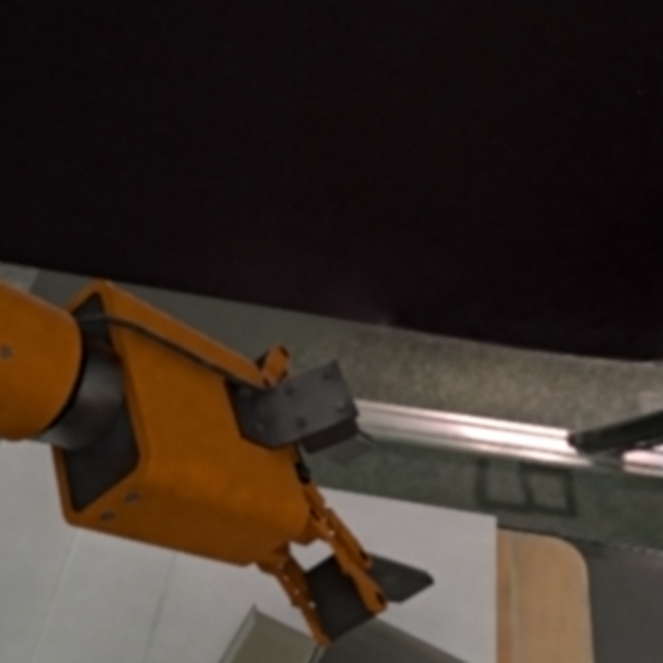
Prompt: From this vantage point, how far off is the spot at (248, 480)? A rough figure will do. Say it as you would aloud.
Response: Twenty-eight centimetres.

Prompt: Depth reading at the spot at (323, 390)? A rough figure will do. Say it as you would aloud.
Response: Thirty-one centimetres.

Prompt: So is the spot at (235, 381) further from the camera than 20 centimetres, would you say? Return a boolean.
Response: True

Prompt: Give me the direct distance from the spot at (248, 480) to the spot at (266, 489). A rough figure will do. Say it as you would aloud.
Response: One centimetre.

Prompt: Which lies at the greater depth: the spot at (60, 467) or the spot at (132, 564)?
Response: The spot at (132, 564).

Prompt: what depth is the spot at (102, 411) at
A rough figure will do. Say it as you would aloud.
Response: Twenty-five centimetres.

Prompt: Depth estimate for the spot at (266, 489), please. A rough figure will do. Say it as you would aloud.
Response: Twenty-eight centimetres.

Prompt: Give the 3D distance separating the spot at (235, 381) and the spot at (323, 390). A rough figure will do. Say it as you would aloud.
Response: Three centimetres.

